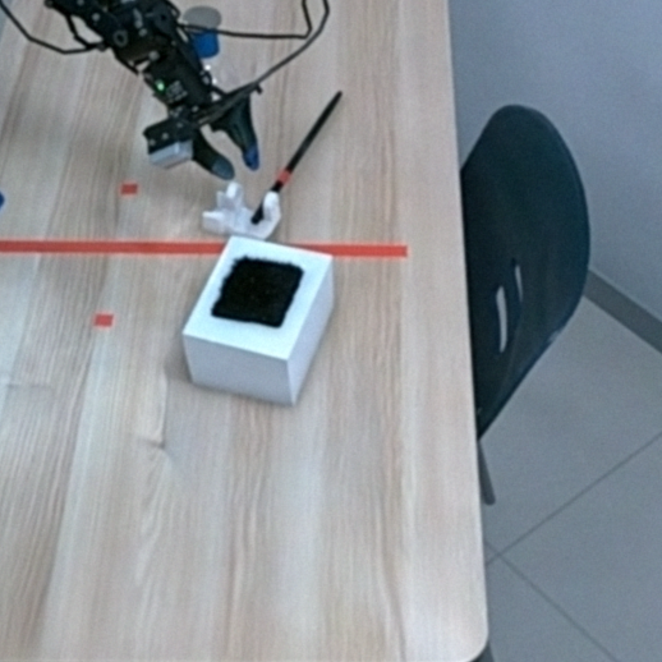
Prompt: From where the camera is, is the spot at (488, 31) the more distant one compared to the white rod holder at (239, 219)?
Response: Yes.

Prompt: Give an estimate of the distance between the white rod holder at (239, 219) and the white box at (212, 348). Give it in m. Digits only.
Response: 0.25

Prompt: Estimate the true distance between the spot at (340, 460) and the spot at (501, 55). Give it in m. Digits only.
Response: 1.24

Prompt: how much farther is the spot at (311, 8) compared to the spot at (340, 460)
Give it in m. Digits only.
Response: 0.55

Prompt: The white box at (212, 348) vs the spot at (298, 178): is the first one nearer the camera?
Response: Yes.

Prompt: How far off is the spot at (467, 418) from whoever took this picture, in m? Digits only.
Response: 1.48

Prompt: What distance is the spot at (593, 136) from the camera at, in m? Digits only.
Response: 2.39

Prompt: What depth does the camera see the spot at (501, 55) at, in m? Digits only.
Response: 2.48

